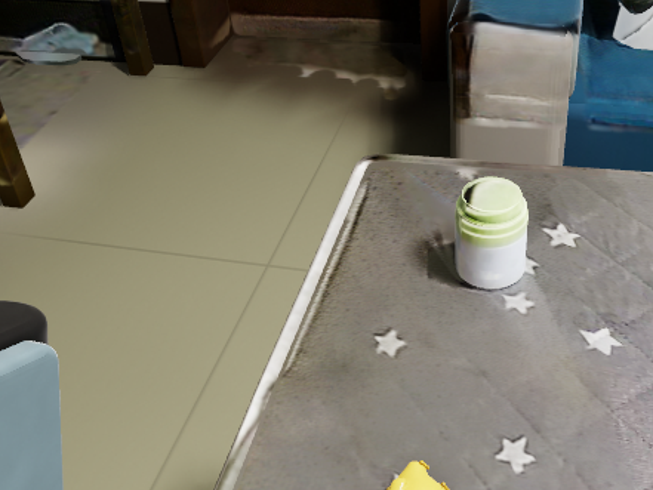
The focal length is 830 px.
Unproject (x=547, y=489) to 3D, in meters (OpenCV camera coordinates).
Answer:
(0.137, 0.150, 0.516)

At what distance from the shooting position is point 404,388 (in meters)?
0.589

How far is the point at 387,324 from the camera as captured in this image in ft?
2.094

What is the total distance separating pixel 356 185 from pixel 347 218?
0.161 ft

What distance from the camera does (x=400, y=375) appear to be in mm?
598

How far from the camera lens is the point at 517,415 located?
1.841 feet

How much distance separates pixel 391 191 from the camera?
77.0cm

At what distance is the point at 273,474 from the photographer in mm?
546

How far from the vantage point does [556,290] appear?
0.648m

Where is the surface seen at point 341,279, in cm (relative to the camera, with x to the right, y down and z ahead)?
(1.3, 2.8, 68.4)

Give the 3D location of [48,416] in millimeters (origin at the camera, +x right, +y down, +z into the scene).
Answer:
(-30, 19, 93)

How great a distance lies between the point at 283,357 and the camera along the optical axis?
2.042ft

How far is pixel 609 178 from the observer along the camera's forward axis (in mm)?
753

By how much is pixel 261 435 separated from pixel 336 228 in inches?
8.82
